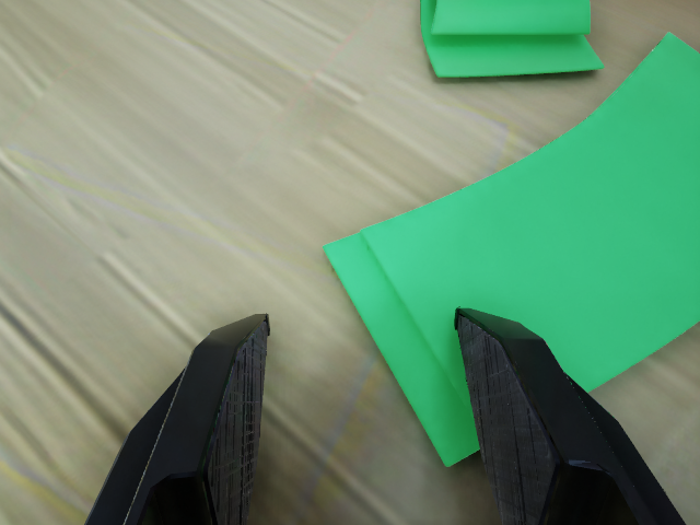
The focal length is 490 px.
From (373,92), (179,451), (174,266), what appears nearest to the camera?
(179,451)

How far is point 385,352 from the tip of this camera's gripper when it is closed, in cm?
1.3

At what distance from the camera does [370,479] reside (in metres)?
0.105

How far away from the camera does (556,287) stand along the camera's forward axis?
12.0cm

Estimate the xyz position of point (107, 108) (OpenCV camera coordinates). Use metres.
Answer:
(-0.074, -0.047, 0.149)

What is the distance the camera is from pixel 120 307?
12.1cm

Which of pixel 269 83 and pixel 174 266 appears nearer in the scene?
pixel 174 266

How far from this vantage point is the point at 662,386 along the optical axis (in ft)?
0.371

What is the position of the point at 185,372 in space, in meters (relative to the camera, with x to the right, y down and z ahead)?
(-0.025, 0.017, 0.075)

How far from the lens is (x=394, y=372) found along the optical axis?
112 mm

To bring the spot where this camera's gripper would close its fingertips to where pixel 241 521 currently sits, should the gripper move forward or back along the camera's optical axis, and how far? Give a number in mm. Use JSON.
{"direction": "back", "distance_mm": 34}

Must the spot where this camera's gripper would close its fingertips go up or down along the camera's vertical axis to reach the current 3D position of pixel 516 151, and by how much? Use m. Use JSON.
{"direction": "up", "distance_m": 0.041}

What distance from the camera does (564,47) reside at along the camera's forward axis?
0.156 m

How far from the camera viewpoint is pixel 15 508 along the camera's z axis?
0.102 metres

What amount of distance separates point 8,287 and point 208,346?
0.076 metres

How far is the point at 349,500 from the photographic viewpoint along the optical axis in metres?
0.103

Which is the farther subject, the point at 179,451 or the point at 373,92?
the point at 373,92

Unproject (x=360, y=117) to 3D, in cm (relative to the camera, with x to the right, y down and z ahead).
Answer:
(0.3, -4.4, 14.7)

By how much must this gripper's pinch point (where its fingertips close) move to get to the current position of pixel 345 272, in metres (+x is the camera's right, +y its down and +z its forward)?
(-0.006, -0.007, 0.012)

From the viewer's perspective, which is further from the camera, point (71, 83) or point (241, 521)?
point (71, 83)

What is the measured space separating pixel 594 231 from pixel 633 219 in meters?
0.012

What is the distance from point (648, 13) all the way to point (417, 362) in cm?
14.8

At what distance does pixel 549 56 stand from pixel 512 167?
4.6cm

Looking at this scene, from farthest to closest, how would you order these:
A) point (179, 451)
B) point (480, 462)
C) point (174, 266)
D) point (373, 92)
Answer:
point (373, 92) → point (174, 266) → point (480, 462) → point (179, 451)

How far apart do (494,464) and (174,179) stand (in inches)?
4.26

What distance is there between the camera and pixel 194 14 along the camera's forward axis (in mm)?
166

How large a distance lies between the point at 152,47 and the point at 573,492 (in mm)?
167
